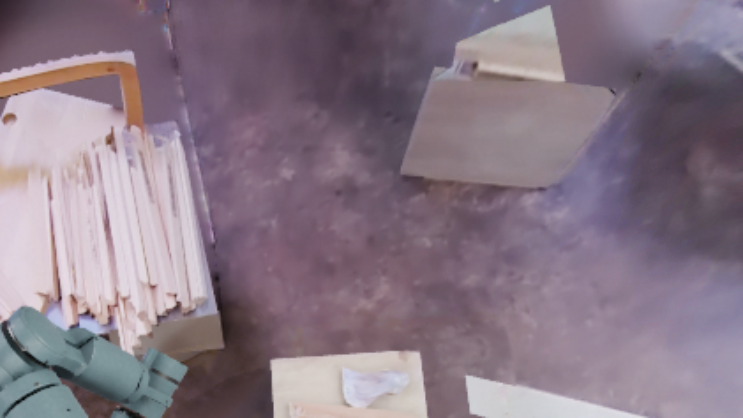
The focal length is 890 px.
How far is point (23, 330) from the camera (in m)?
1.207
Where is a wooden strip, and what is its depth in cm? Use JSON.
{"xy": [96, 306], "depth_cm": 190.1}
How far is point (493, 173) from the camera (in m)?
2.585
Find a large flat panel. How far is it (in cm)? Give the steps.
Location: (540, 134)
Edge pixels: (415, 120), (585, 141)
Apparent span = √((585 − 415)² + (141 − 120)²) = 171 px
True span ≈ 46.4 cm
Depth = focal length × true span ÷ apparent span = 890 × 46.4 ÷ 171 = 241.5 cm
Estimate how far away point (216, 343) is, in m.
2.386
